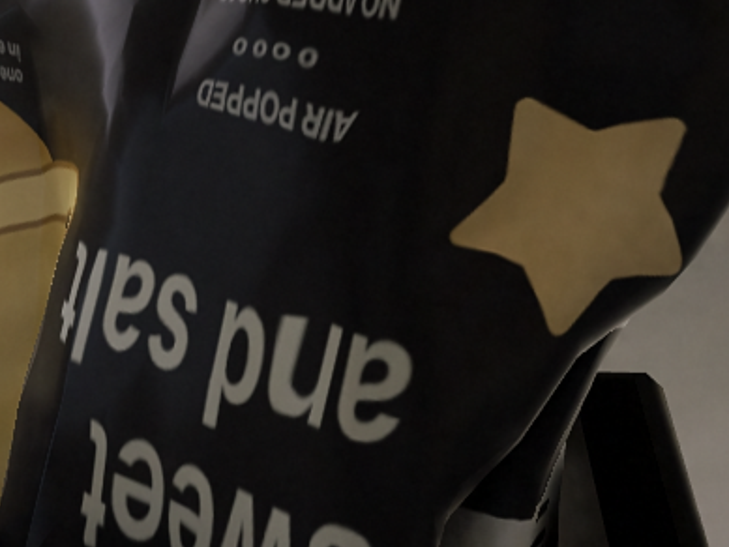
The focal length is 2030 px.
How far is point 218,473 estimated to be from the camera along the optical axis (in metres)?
0.125

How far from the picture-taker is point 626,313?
12.2cm

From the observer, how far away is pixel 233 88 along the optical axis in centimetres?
12.8

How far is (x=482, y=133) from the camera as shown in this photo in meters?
0.119

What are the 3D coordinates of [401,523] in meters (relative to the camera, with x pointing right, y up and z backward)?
(0.002, -0.014, -0.116)

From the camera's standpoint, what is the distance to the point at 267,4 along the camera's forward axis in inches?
4.95

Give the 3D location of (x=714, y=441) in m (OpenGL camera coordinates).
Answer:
(0.087, -0.042, -0.506)

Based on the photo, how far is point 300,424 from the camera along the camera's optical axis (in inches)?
4.74

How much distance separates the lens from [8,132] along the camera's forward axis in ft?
0.540

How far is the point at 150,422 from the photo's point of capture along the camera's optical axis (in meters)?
0.131

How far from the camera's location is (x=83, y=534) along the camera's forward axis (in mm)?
136
